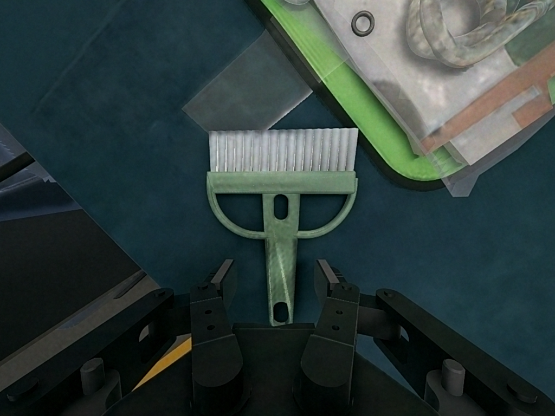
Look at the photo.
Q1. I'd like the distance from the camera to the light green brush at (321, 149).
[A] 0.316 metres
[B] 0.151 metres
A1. [B]

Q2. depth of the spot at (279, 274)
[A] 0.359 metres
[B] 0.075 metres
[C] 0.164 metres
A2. [C]

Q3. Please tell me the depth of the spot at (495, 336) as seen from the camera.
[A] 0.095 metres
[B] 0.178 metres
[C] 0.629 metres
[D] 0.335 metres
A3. [B]

